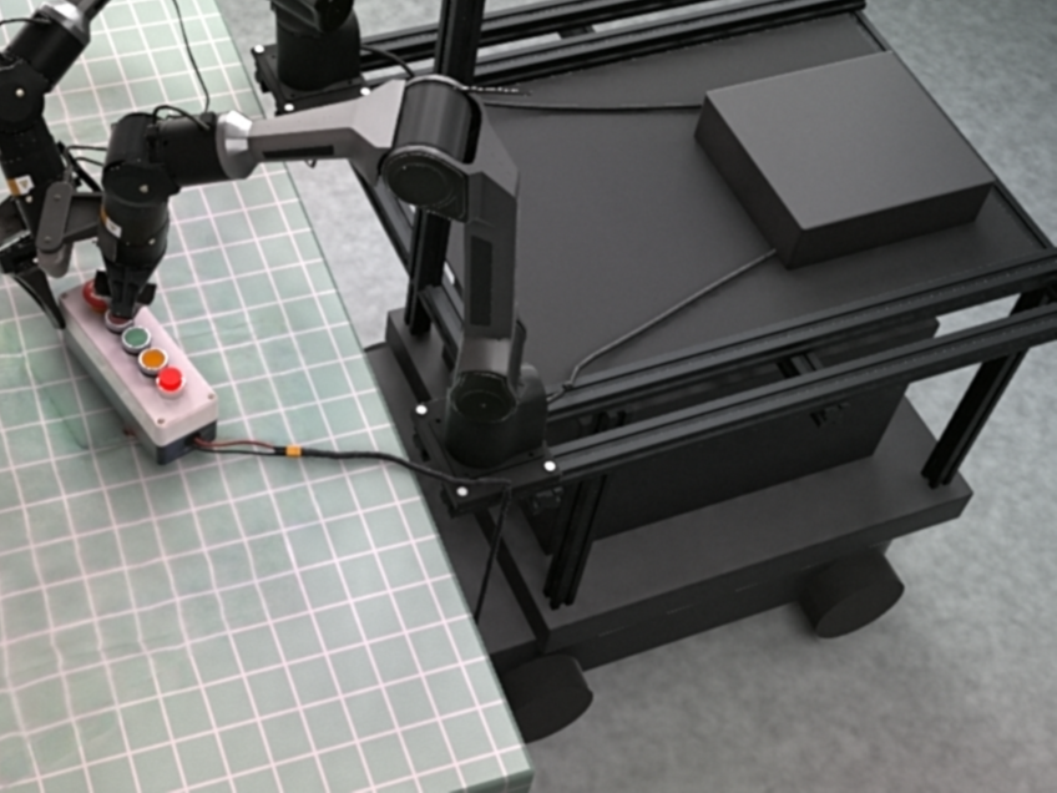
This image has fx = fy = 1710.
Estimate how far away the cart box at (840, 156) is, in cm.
199.5
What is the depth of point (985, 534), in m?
2.580
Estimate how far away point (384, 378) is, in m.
2.408
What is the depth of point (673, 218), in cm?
195.9
